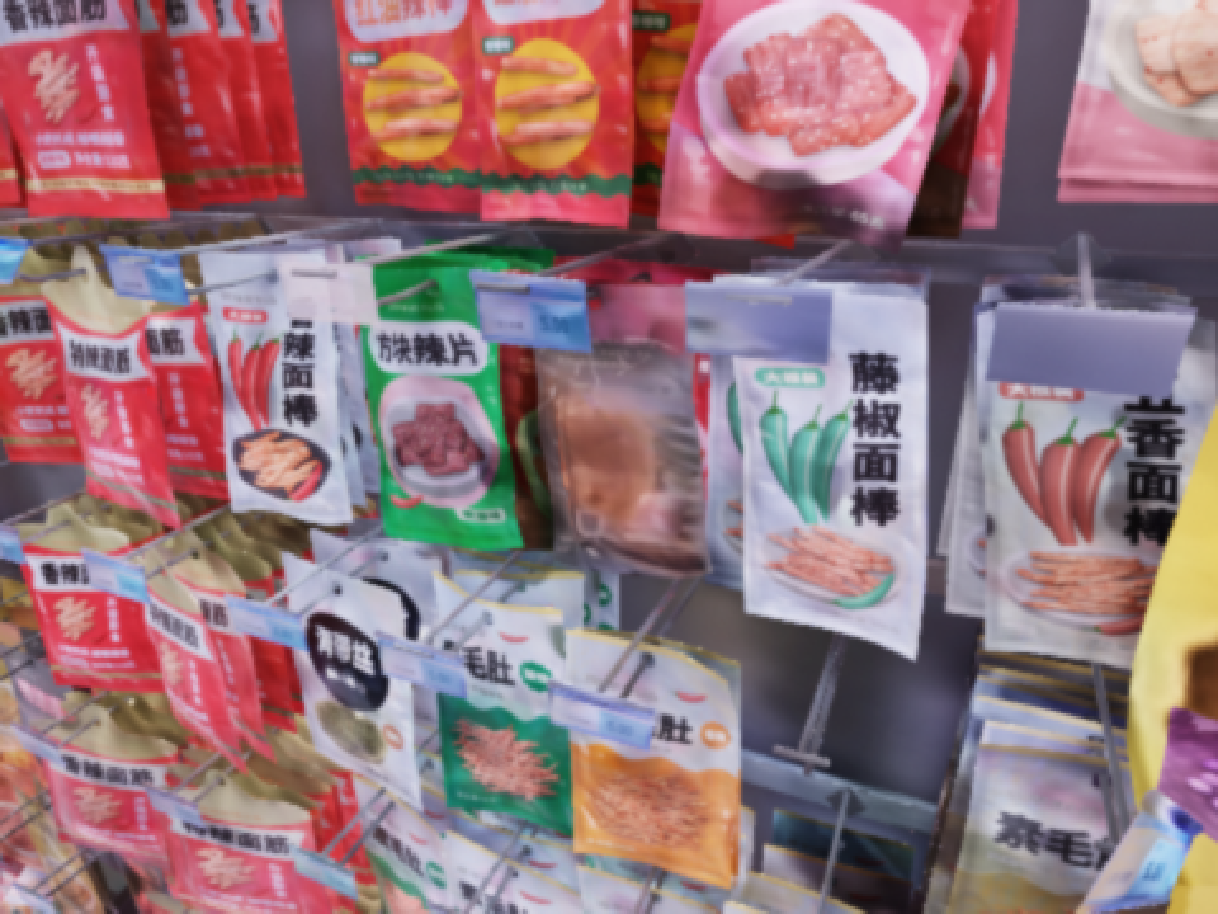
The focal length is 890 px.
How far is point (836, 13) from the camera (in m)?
0.560
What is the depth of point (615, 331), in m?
0.675
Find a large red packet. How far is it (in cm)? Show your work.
Location: (102, 410)
Opposite edges: (83, 246), (141, 509)
Size in the image = √((141 - 83)² + (509 - 246)²) = 269 px
True size ≈ 26.9 cm
Distance = focal length · true size / size in the image = 890 · 26.9 / 269 = 89.0 cm
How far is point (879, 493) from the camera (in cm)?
62.8
